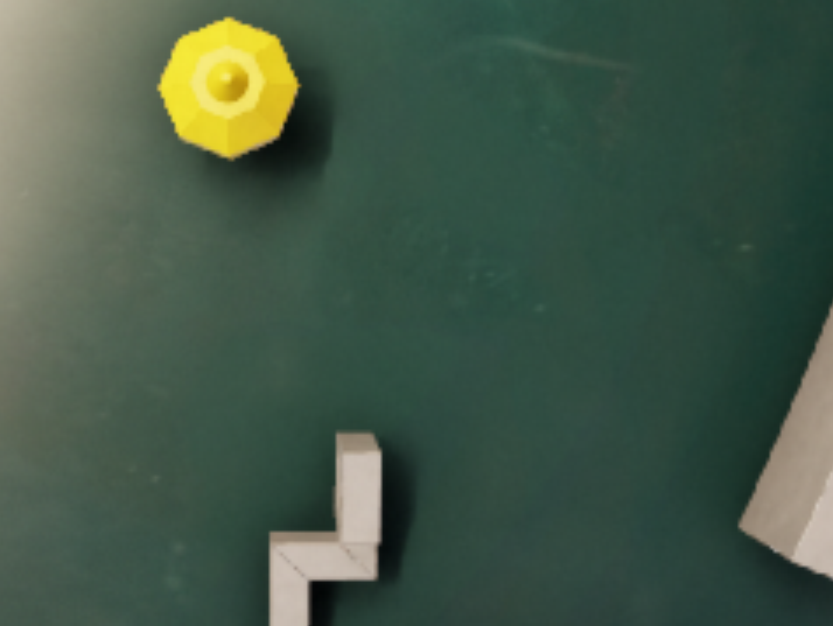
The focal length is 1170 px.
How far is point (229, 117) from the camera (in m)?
0.217
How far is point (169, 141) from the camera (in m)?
0.246
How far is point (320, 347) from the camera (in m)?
0.248
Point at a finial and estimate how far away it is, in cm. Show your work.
Location: (250, 71)
Endpoints: (203, 150), (252, 28)
Size in the image = sqrt((252 - 203)^2 + (150 - 28)^2) = 131 px
Real size: about 2.6 cm
Distance from the camera = focal length * real size / size in the image = 1170 * 2.6 / 131 = 23.2 cm
